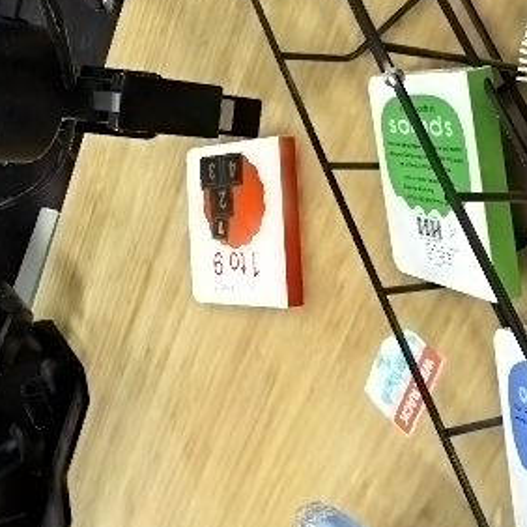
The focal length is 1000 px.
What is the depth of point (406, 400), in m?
0.516
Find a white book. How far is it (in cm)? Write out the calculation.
Location: (232, 208)
Opposite edges: (239, 142), (248, 304)
Span in the image = √((248 − 239)² + (304 − 142)²) = 162 px
True span ≈ 9.8 cm
Depth = focal length × true span / span in the image = 1000 × 9.8 / 162 = 60.5 cm
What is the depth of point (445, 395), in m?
0.495
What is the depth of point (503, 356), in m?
0.441
